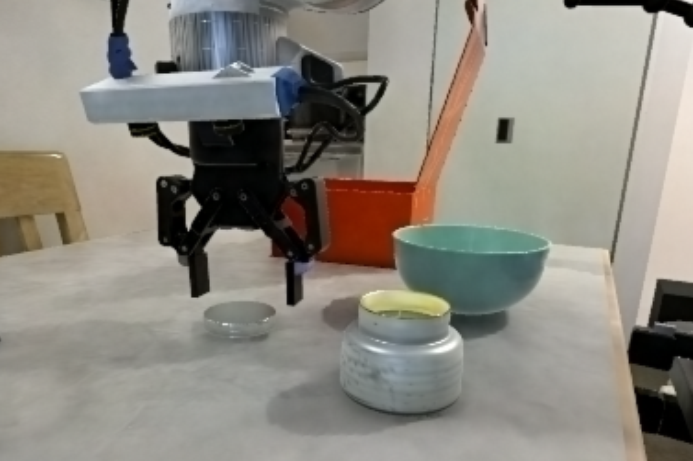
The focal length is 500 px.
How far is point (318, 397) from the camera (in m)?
0.322
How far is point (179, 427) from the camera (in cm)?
28.5
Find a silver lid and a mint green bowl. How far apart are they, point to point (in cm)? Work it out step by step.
Silver lid: at (234, 313), depth ≈ 43.5 cm
Mint green bowl: at (475, 272), depth ≈ 42.5 cm
Gap in the image plane ≈ 21.1 cm
Depth gap = 43.5 - 42.5 = 1.0 cm
Total distance = √(gap in the image plane² + depth gap²) = √(21.1² + 1.0²) = 21.1 cm
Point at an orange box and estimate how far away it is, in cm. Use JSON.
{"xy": [364, 212], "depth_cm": 64.5}
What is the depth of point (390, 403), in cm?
29.8
